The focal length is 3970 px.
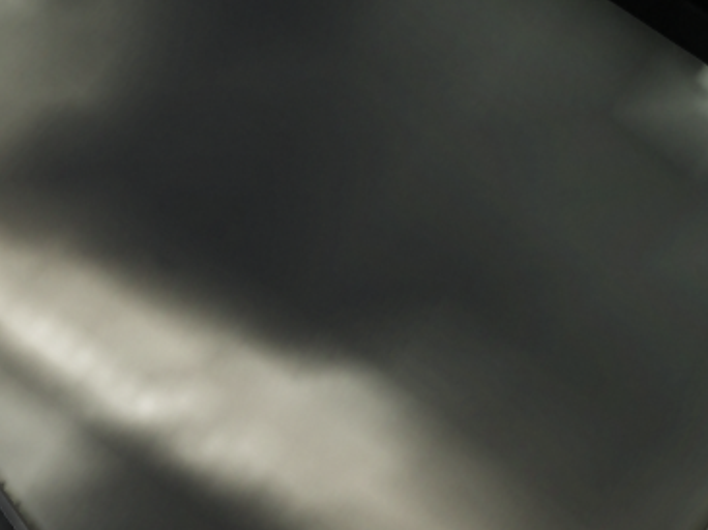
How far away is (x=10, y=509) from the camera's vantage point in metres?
0.521

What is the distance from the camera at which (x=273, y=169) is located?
53.5cm

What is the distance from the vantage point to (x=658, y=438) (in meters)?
0.535

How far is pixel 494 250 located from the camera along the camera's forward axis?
53.7 centimetres

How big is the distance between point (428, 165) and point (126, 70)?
4.3cm

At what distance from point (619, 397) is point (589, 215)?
0.026m

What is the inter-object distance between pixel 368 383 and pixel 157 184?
39 millimetres

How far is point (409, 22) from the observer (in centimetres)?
54.3

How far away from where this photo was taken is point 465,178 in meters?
0.539

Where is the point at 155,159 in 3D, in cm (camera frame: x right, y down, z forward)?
(-2.7, -1.4, 53.2)

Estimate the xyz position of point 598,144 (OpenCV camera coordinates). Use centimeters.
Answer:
(3.4, -1.7, 54.4)

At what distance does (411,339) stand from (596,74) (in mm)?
47

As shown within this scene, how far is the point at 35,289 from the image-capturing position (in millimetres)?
525

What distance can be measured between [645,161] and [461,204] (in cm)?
2.7

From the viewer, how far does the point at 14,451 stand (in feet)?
1.702

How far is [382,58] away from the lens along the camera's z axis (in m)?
0.541

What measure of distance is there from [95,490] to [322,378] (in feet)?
0.112

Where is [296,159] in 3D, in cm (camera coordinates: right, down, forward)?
(-0.8, -1.4, 53.6)
